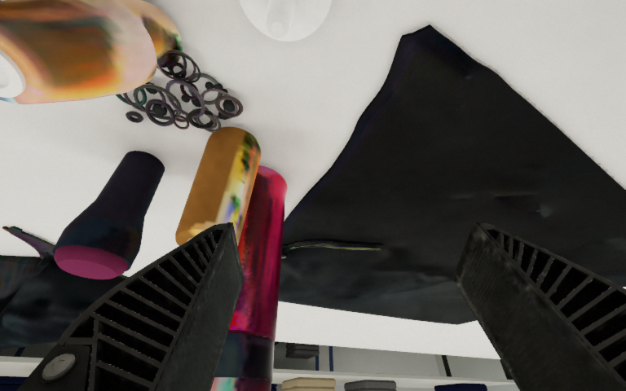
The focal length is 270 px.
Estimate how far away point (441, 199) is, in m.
0.331
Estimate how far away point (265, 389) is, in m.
0.185
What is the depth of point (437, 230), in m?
0.385
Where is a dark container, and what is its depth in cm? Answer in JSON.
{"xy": [78, 247], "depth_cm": 19.6}
